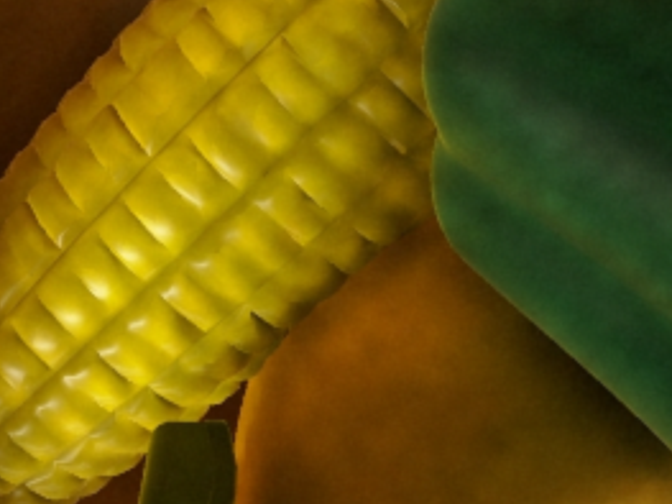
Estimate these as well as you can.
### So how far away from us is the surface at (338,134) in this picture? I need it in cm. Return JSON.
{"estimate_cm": 15.6}

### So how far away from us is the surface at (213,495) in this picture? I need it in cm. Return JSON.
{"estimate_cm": 14.7}

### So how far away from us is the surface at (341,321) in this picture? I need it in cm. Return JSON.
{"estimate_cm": 16.5}

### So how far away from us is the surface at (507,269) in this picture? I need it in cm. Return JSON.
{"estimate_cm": 14.5}

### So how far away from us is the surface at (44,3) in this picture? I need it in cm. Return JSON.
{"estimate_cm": 17.9}

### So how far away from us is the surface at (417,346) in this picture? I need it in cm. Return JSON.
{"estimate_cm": 15.8}

